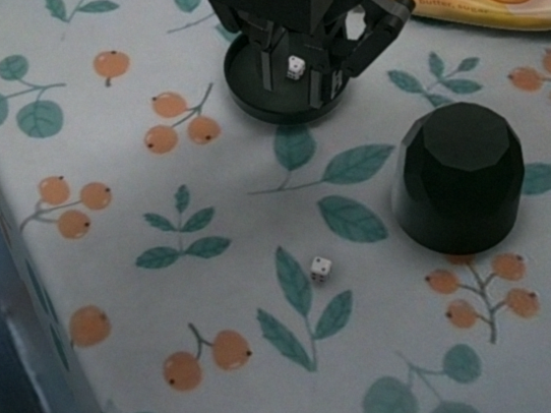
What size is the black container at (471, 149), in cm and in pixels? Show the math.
Real span ≈ 9.1 cm
Opposite edges: (446, 254), (471, 102)
Span in the image = √((471 - 446)² + (254 - 102)²) = 154 px
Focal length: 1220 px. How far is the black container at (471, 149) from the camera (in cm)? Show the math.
Distance = focal length · real span / span in the image = 1220 · 9.1 / 154 = 72.1 cm
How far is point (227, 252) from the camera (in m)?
0.728
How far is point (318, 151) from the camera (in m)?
0.773
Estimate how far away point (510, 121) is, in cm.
77.9
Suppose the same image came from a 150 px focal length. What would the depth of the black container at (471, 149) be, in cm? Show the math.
Distance = focal length · real span / span in the image = 150 · 9.1 / 154 = 8.9 cm
